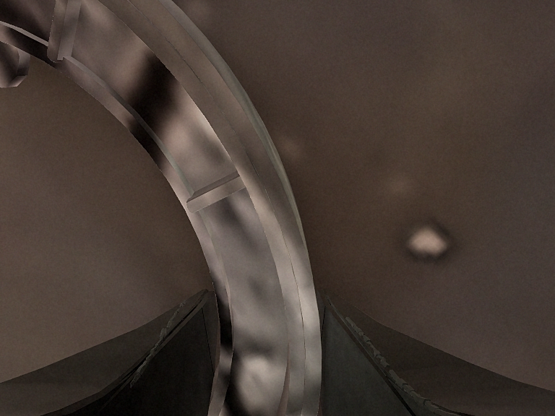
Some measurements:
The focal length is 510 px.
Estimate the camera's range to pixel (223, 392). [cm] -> 10.6
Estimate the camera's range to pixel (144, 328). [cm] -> 7.7
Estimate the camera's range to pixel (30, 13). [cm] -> 8.7
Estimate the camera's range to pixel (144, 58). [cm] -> 8.9
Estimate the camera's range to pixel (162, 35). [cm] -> 7.9
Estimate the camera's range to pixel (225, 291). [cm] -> 9.9
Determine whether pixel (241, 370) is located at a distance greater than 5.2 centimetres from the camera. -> Yep.
